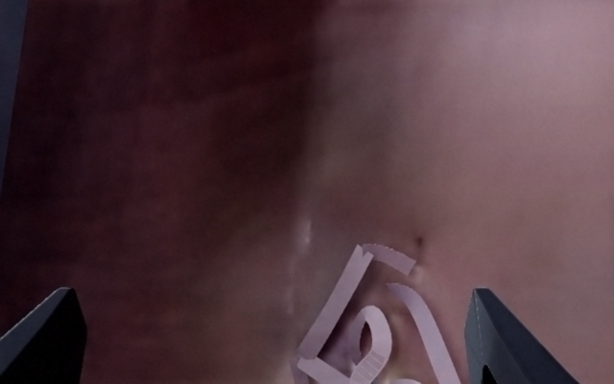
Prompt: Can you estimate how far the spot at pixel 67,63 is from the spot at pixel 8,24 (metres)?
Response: 0.19 metres.

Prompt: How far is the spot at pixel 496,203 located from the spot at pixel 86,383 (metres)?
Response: 0.83 metres.

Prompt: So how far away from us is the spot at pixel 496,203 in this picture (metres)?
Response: 0.92 metres.

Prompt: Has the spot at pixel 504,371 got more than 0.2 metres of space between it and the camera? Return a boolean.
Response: False

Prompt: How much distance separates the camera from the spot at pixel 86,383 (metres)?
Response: 1.28 metres.

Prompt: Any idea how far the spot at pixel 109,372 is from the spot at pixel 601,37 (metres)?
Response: 0.98 metres.

